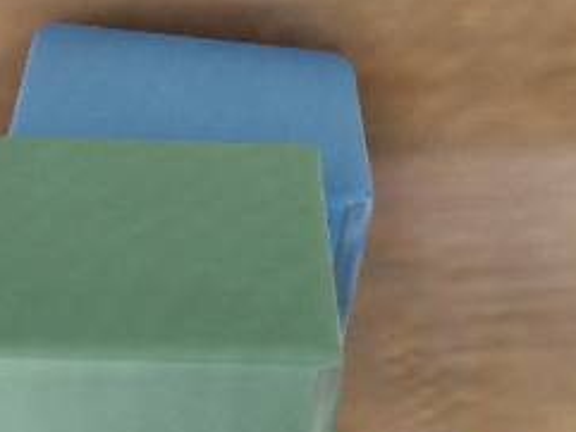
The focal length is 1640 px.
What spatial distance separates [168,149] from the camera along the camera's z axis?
125mm

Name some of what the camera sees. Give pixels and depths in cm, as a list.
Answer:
- green block [75, 361]: 10.0 cm

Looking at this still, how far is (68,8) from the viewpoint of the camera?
0.498 feet

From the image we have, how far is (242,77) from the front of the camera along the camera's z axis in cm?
14.7

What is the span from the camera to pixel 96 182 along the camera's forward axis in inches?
4.70

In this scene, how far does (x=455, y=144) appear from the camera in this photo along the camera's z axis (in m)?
0.16

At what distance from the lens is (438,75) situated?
0.16m

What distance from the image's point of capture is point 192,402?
10.2 centimetres

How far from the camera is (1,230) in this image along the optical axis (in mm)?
112
